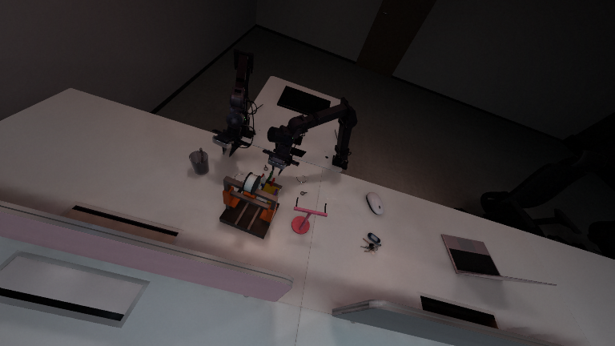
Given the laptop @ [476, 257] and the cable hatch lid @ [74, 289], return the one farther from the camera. The laptop.
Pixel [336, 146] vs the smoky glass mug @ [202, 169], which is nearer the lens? The smoky glass mug @ [202, 169].
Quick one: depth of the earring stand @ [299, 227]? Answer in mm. 865 millimeters.
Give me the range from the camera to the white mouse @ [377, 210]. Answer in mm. 1042 millimeters.
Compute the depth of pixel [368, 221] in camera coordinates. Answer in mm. 1016 millimeters.
